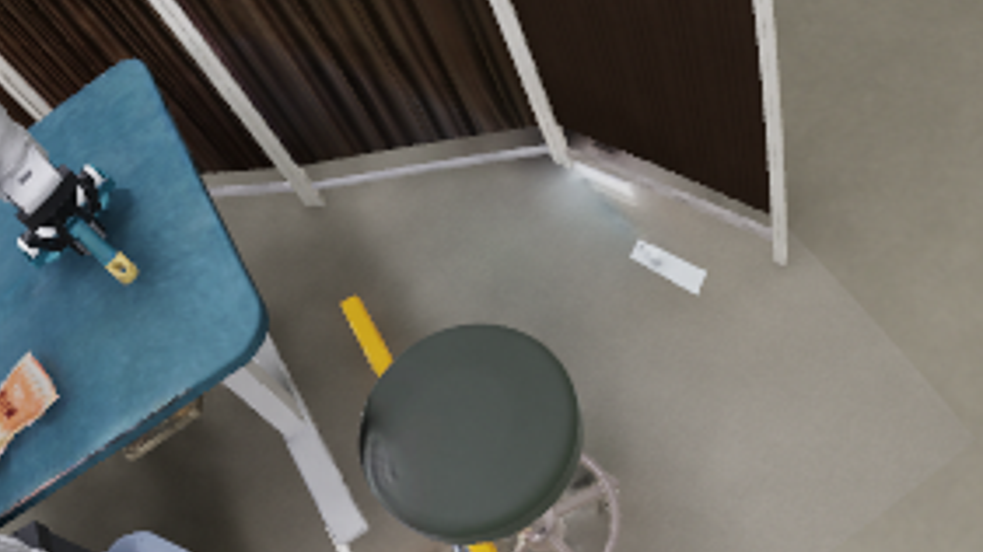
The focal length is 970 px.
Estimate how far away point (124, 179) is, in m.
1.441
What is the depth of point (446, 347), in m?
1.358
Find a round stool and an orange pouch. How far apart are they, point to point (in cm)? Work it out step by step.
Round stool: pixel (439, 466), depth ≈ 127.7 cm
Orange pouch: pixel (1, 420), depth ≈ 128.4 cm
Offset across the image ≈ 60.4 cm
Depth offset = 128.4 − 127.7 = 0.7 cm
Straight-line distance = √(offset across the image² + depth offset²) = √(60.4² + 0.7²) = 60.4 cm
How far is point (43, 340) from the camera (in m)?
1.353
